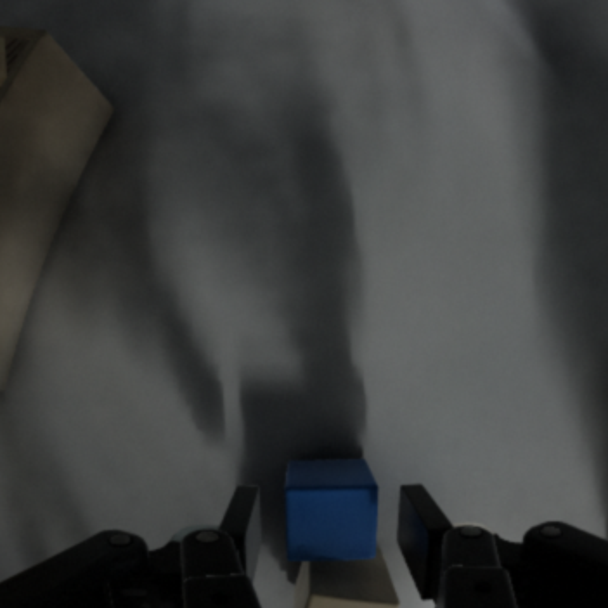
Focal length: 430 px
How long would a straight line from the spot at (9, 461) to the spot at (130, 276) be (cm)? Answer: 10.5 cm
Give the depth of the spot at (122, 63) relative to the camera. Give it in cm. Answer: 16.1 cm
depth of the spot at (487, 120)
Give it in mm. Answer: 159 mm
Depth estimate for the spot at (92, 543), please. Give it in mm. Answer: 73 mm
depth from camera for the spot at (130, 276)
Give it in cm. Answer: 15.5 cm
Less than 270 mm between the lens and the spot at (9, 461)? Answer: yes
